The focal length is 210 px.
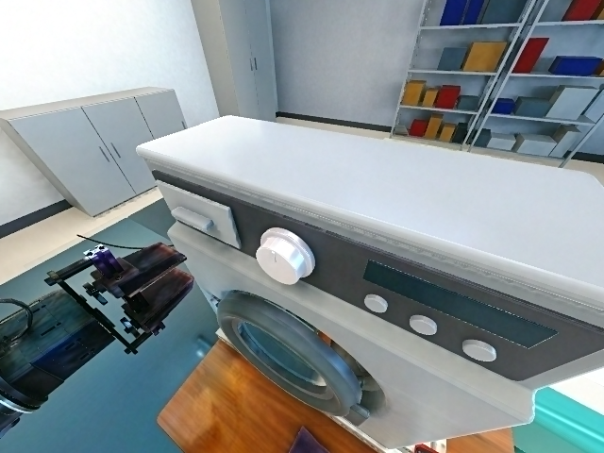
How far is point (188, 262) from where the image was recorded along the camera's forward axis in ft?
0.953

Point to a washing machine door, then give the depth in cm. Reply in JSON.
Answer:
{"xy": [339, 388], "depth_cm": 22.2}

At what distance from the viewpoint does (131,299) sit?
15.9cm

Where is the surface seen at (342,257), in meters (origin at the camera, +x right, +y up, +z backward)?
(0.028, -0.021, -0.147)

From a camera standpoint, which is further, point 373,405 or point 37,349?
point 373,405

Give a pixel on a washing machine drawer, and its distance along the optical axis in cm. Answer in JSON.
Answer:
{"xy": [198, 210], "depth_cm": 20.5}

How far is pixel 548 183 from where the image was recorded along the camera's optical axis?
0.145m

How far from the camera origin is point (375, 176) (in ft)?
0.514

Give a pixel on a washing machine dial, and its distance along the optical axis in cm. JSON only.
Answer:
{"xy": [279, 254], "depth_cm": 15.0}

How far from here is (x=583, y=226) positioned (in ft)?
0.369

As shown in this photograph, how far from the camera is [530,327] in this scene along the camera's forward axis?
4.15 inches

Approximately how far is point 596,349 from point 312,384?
31.1 centimetres

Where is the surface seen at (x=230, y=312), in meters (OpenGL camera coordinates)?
(-0.088, -0.106, -0.260)

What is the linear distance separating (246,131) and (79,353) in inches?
8.97

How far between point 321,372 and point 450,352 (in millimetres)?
123

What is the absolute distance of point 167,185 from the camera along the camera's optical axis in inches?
8.21

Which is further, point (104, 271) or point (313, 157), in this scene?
point (313, 157)

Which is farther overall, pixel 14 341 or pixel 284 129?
pixel 284 129

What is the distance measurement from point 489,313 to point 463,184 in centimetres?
8.3

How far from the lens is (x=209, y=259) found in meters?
0.240
